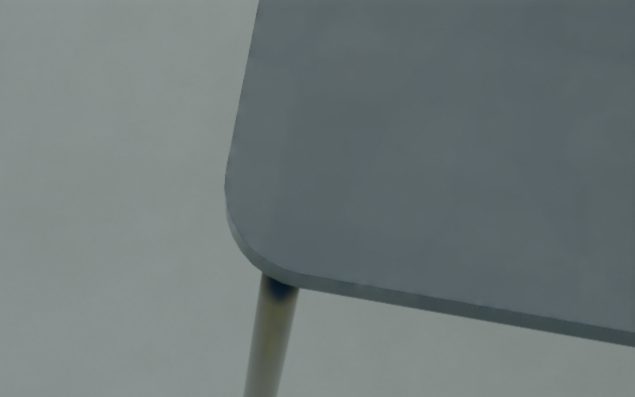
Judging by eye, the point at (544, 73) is 35.2 inches from the camera.
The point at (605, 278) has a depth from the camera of 34.2 inches.
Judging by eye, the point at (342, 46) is 35.2 inches from the camera.
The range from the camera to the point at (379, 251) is 34.2 inches.
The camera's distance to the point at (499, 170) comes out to 34.7 inches.
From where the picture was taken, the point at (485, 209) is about 34.5 inches away.
